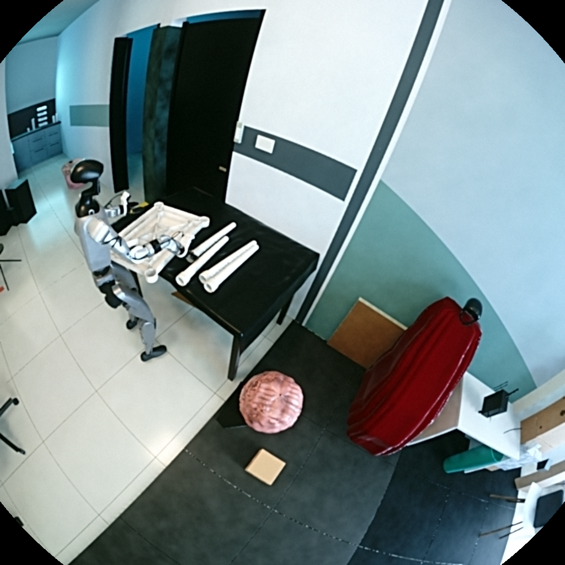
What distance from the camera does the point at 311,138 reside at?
1.17 metres

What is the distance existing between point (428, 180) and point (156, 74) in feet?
7.07

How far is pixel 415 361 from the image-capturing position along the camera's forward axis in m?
1.11

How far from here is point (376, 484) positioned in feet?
3.91

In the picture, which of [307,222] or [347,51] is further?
[307,222]

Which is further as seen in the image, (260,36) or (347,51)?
(260,36)

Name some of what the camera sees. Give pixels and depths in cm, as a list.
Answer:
- small carton [266, 461]: 113.2 cm
- white table leg [211, 273]: 110.4 cm

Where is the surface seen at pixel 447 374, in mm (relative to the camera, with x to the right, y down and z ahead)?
(886, 493, 1051)

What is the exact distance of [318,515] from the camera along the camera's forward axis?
1007 mm

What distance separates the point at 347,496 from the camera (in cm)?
111.7

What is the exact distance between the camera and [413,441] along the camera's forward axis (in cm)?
136.5

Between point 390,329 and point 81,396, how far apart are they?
213.5 cm

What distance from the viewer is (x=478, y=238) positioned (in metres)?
0.95

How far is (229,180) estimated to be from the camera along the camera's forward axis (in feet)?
5.30

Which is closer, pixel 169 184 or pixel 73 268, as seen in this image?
pixel 73 268

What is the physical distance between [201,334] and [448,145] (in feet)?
6.30

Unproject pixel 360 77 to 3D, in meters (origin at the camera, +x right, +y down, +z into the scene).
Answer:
(0.370, -0.979, 0.849)

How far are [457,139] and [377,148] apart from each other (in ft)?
1.33
